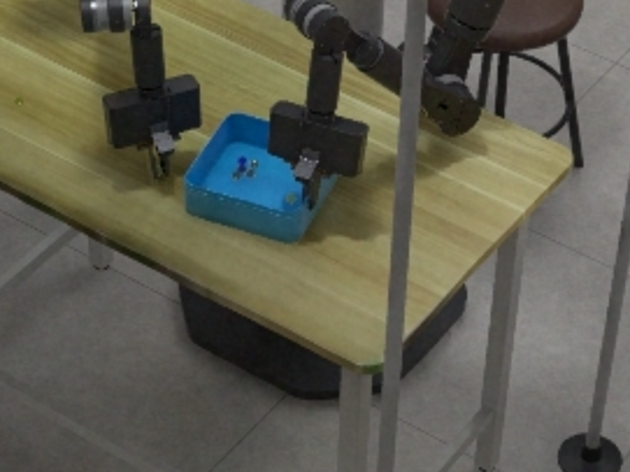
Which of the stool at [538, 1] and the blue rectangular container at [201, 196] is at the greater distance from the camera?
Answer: stool
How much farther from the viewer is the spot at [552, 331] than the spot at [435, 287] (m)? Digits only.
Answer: 0.98
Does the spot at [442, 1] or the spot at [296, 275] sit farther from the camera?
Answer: spot at [442, 1]
